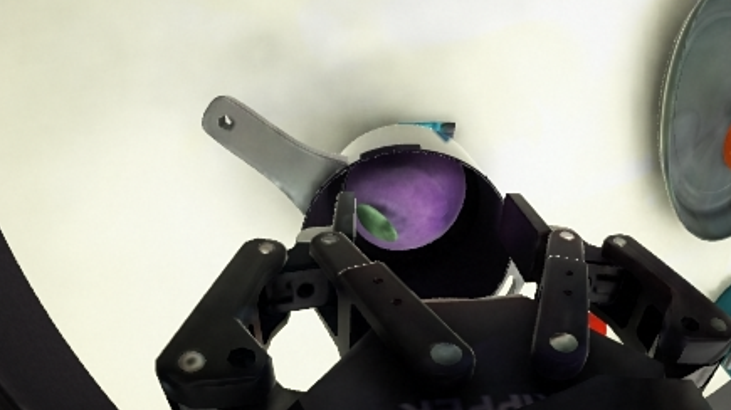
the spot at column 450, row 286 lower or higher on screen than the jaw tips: lower
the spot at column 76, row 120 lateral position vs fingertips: 0.248 meters to the left
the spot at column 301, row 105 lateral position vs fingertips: 0.068 meters to the left
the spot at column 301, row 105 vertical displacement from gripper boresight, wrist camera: 0.022 meters up
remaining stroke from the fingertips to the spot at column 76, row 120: 0.103 meters
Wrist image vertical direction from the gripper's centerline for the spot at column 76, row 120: up
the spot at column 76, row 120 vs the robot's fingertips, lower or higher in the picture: higher
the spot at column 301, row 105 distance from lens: 0.273 meters
